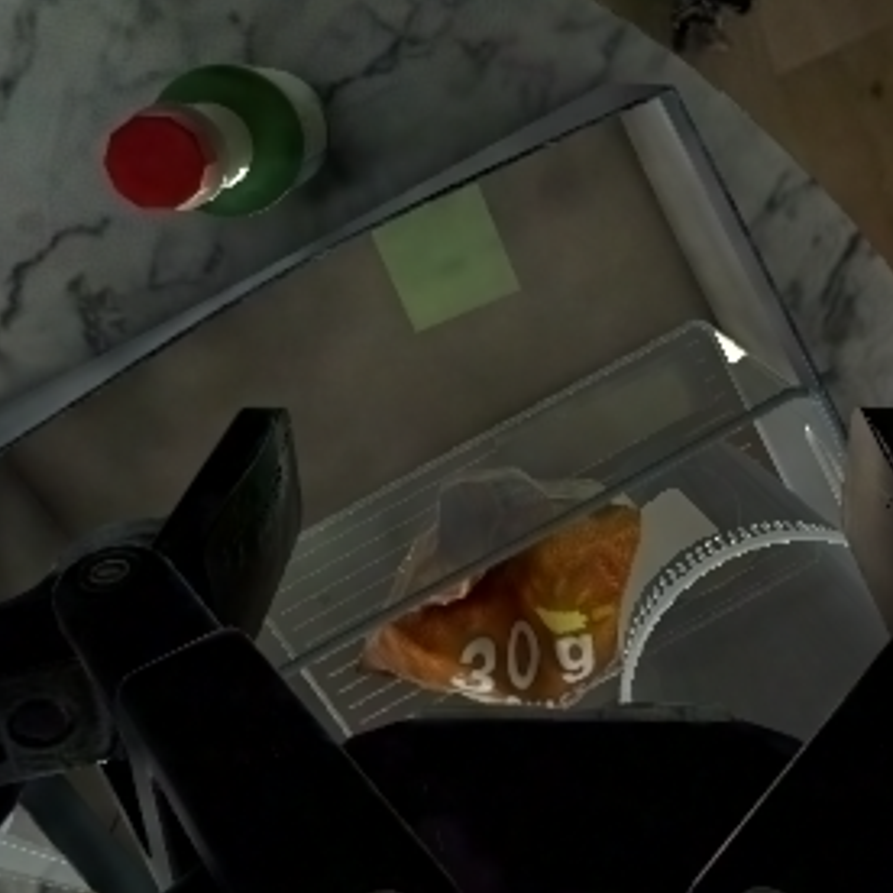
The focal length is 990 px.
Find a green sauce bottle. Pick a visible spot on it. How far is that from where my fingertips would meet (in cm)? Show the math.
Where the fingertips would meet: at (573, 420), depth ≈ 16.5 cm
Green sauce bottle: at (260, 140), depth ≈ 30.0 cm
Forward = object depth - fingertip depth = 30.0 - 16.5 = 13.5 cm
Right of the fingertips ≈ -9.4 cm
Down from the fingertips ≈ -7.3 cm
Distance = √(forward² + right² + down²) = √(13.5² + (-9.4)² + (-7.3)²) = 18.0 cm
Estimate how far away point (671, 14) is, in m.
1.111
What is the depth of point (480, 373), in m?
0.442
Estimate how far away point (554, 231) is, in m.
0.431
